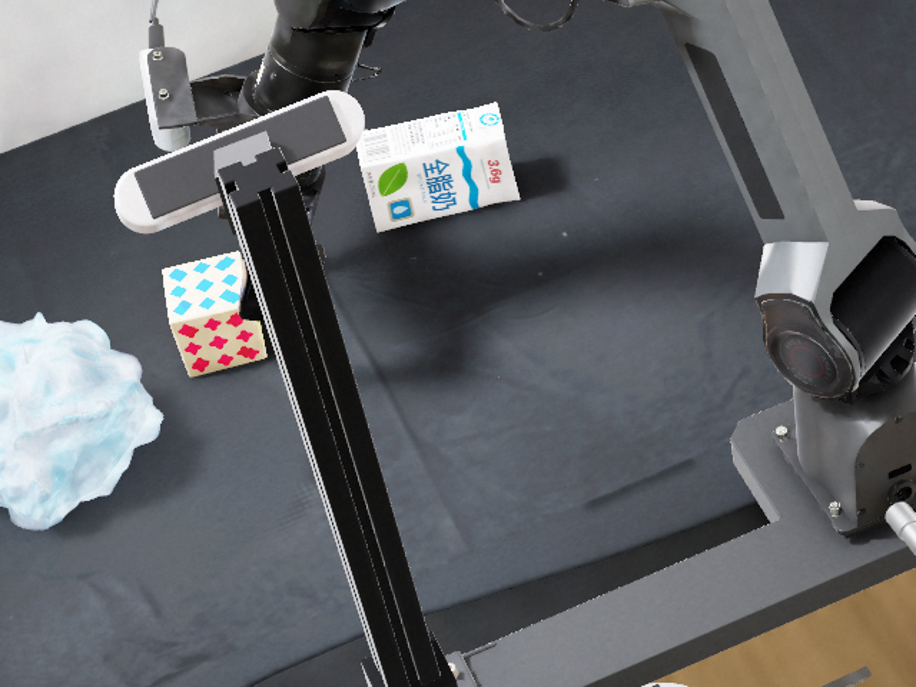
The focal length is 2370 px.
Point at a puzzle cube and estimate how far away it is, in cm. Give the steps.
Pixel: (199, 296)
Edge pixels: (199, 260), (226, 368)
Size in the image = √((226 - 199)² + (368 - 260)²) = 111 px
Real size ≈ 7.7 cm
Depth = focal length · real size / size in the image = 2370 · 7.7 / 111 = 164.4 cm
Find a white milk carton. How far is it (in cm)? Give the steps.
Pixel: (427, 152)
Edge pixels: (365, 182), (506, 150)
Size in the image = √((506 - 365)² + (182 - 150)²) = 145 px
Real size ≈ 10.3 cm
Depth = focal length · real size / size in the image = 2370 · 10.3 / 145 = 168.4 cm
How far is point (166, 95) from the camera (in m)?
1.53
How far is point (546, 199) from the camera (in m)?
1.72
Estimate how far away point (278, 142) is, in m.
1.11
